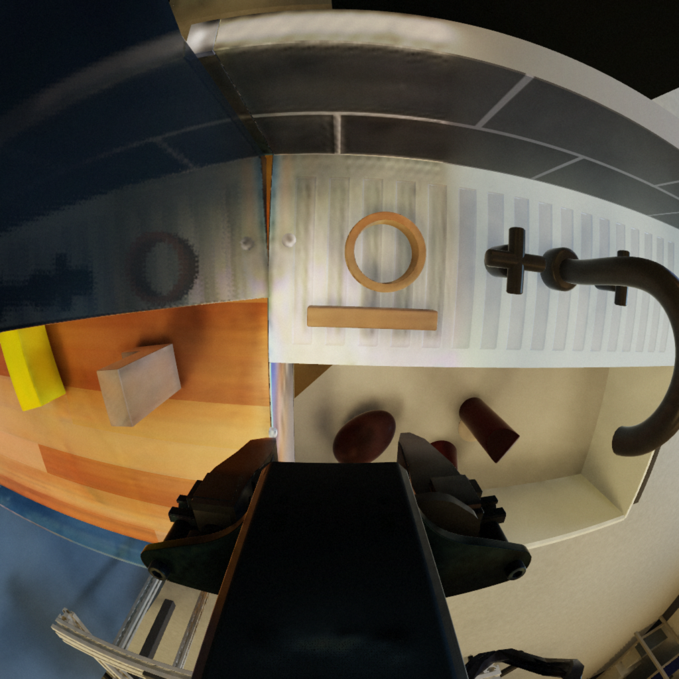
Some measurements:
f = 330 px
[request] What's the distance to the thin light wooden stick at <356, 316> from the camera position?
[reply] Roughly 16.8 cm.
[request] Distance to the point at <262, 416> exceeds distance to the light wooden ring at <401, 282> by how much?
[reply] Roughly 3.0 cm.
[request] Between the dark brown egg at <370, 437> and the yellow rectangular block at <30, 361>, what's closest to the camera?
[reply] The yellow rectangular block.
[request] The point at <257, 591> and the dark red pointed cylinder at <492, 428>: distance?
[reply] Roughly 23.4 cm.
